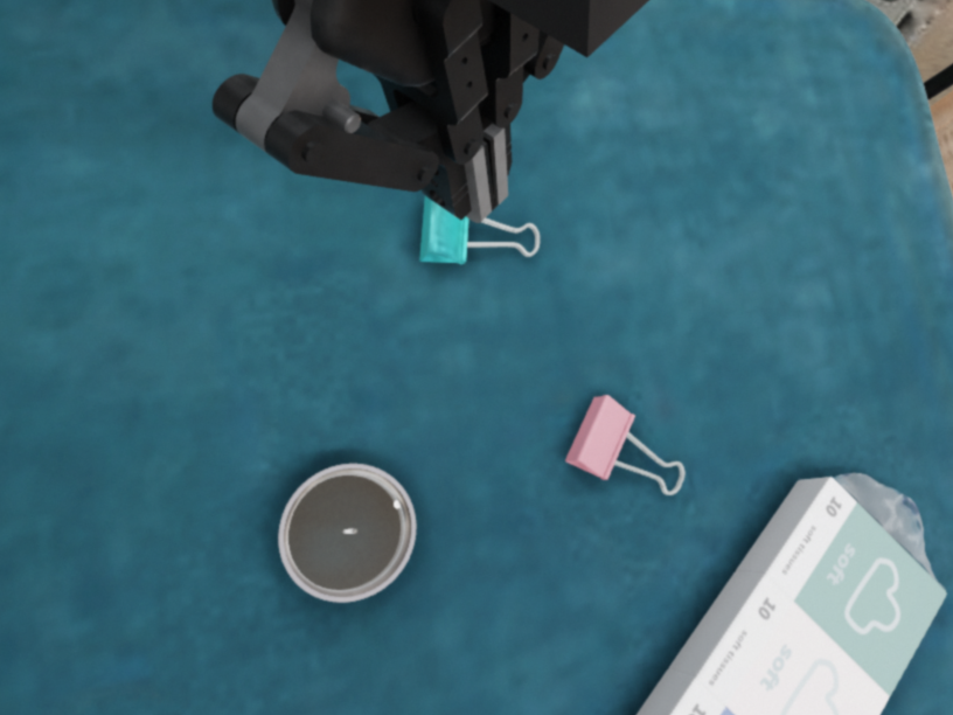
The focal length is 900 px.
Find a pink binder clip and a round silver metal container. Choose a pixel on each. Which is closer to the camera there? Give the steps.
Pink binder clip: at (610, 438), depth ≈ 40.2 cm
Round silver metal container: at (329, 518), depth ≈ 35.5 cm
Comparison: 35.5 < 40.2
Answer: round silver metal container
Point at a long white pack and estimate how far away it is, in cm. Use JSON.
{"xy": [769, 674], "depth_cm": 37.6}
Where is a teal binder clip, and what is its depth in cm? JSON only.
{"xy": [447, 235], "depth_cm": 40.0}
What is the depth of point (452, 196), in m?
0.274
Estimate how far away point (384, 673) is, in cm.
35.3
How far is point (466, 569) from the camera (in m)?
0.374
